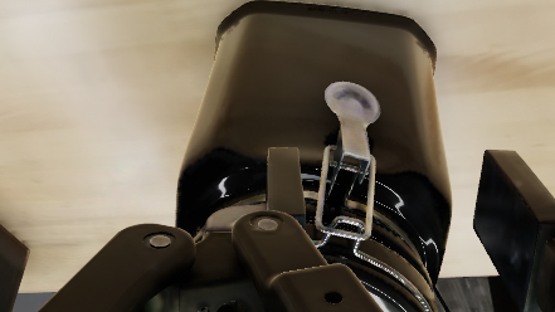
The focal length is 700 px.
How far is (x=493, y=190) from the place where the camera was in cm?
15.9

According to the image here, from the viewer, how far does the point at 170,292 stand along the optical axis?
116mm

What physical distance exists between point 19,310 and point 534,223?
1090 millimetres

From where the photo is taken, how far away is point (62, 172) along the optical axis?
47.0cm

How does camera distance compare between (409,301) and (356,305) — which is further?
(409,301)

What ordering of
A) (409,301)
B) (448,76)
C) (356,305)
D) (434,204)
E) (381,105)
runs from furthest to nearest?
(448,76)
(381,105)
(434,204)
(409,301)
(356,305)

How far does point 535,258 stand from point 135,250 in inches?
3.01

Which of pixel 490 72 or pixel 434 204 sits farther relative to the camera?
pixel 490 72

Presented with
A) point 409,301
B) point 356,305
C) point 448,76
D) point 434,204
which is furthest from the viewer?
point 448,76

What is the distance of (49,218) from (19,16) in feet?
0.523

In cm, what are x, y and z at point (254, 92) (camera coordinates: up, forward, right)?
(2.8, 31.1, -1.0)

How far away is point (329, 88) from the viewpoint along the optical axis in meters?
0.290

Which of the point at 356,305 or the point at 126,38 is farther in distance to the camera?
the point at 126,38

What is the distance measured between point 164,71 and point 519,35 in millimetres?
199

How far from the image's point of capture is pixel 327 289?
0.097 metres

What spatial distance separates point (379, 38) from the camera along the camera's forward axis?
0.355 meters

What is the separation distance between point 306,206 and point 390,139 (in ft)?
0.175

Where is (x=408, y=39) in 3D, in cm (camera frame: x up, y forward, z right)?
(5.9, 36.0, 6.7)

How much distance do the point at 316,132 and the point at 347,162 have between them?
0.86 inches

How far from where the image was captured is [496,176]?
0.520ft

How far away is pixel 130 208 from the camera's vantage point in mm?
484

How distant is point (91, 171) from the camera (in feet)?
1.530

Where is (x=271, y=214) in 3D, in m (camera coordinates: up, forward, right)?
(-0.010, 0.125, -0.001)
